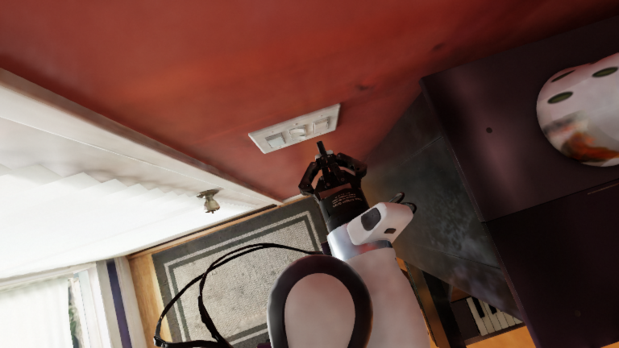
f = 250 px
Q: Distance of the surface at column 143, row 319 relative to the surface at column 374, row 186? Round it.
A: About 166 centimetres
Q: how far apart the switch plate at column 284, row 128 and the surface at column 565, row 162
Round it.
A: About 41 centimetres
Q: how much behind the switch plate at column 284, row 128 is the white key at column 476, row 316
Round it.
A: About 37 centimetres
Q: What's the 3D distance the white key at column 476, row 316 to the surface at column 475, row 341? Round it.
A: About 8 centimetres
